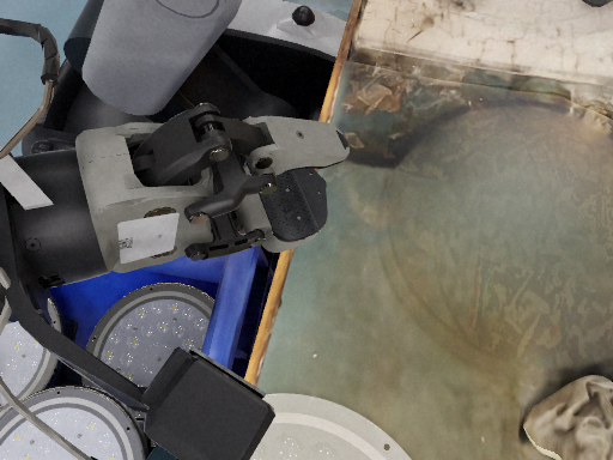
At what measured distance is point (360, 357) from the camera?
0.30 meters

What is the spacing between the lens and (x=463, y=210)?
12.91 inches

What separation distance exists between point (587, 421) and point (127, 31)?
64.4 centimetres

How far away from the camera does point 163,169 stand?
0.18 m

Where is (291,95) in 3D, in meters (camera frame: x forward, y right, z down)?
(1.063, -0.035, -0.312)

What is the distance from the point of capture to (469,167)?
33.9 centimetres

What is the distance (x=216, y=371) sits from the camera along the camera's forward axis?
0.14m

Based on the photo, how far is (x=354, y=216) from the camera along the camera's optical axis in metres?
0.33

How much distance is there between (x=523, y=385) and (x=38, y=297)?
0.27 metres

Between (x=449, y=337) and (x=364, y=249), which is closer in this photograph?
(x=449, y=337)

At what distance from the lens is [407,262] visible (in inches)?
12.48

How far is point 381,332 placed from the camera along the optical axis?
0.990 feet

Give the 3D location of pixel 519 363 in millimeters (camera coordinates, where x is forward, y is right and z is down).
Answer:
(289, 134, 84)

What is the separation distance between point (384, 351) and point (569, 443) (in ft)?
0.37

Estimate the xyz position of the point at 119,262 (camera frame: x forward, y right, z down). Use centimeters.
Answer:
(21.7, -8.8, 1.6)

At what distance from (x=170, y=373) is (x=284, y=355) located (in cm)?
16.6

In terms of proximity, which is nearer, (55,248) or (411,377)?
(55,248)

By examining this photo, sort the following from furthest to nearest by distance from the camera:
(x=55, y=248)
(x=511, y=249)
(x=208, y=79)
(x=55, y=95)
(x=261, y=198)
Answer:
(x=55, y=95)
(x=208, y=79)
(x=511, y=249)
(x=261, y=198)
(x=55, y=248)

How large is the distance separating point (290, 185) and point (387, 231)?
0.325 ft

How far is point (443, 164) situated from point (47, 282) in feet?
0.88

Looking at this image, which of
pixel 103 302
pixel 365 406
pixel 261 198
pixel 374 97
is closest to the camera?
pixel 261 198

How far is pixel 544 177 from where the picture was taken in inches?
13.08
